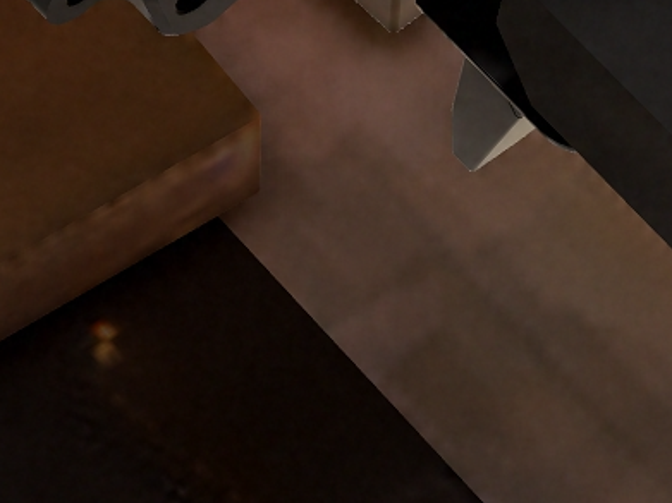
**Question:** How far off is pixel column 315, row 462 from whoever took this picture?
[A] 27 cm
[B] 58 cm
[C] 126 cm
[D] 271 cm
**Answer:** B

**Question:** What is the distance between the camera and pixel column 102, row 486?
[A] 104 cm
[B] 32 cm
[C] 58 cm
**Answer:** C

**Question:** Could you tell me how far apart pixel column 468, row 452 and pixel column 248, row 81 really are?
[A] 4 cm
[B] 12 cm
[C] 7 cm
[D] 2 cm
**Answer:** C

